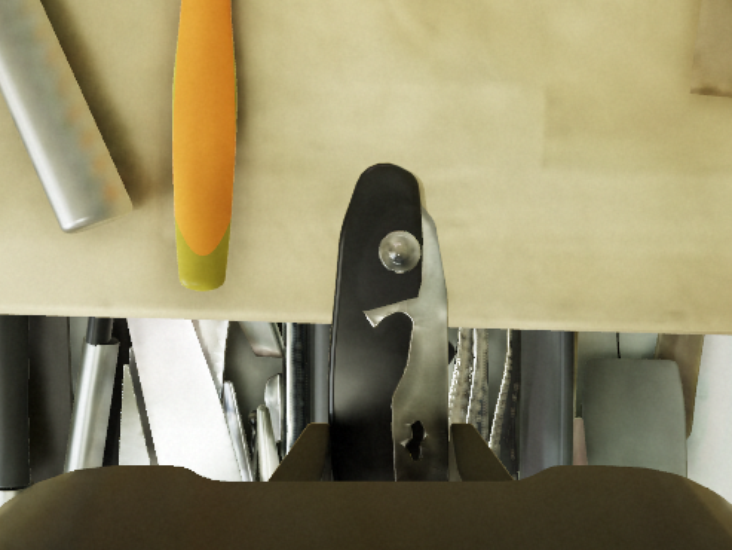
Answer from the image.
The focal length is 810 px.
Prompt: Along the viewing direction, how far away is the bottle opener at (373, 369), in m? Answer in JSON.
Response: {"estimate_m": 0.149}

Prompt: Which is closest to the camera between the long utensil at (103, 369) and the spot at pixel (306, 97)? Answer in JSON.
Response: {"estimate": "spot at pixel (306, 97)"}

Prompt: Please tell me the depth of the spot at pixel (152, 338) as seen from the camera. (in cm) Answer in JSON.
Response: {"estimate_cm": 39.0}

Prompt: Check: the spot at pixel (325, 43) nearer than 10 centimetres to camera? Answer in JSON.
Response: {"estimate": false}

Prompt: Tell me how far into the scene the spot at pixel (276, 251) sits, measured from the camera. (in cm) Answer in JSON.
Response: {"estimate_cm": 22.4}

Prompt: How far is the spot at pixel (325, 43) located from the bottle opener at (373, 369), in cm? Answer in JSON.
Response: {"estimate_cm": 10.9}

